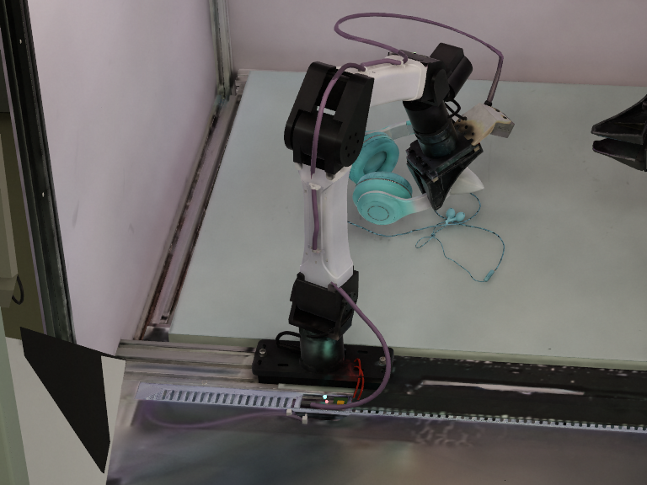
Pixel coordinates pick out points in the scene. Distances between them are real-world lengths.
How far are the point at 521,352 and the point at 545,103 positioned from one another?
0.637 meters

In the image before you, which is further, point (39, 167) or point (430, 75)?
point (430, 75)

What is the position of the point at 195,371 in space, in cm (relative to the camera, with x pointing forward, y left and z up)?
(381.1, 18.5, -18.8)

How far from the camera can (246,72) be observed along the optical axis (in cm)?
445.1

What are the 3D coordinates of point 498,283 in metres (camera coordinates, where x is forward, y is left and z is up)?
(3.939, -0.263, -0.061)

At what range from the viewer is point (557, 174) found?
415.0cm

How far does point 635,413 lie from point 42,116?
982 millimetres

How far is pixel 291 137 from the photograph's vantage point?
358.1 centimetres

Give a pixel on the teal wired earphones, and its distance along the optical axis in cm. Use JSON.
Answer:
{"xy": [449, 212], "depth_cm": 406.4}

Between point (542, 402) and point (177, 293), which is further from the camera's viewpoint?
point (177, 293)

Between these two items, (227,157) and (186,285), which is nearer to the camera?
(186,285)

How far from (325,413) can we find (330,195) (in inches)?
13.11

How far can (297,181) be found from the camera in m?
4.173

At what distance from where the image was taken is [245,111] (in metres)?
4.337

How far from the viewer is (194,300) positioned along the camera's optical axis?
3.946 meters

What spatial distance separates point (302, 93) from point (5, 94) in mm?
2179

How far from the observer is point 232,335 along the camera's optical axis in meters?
3.874

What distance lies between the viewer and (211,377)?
12.491 feet
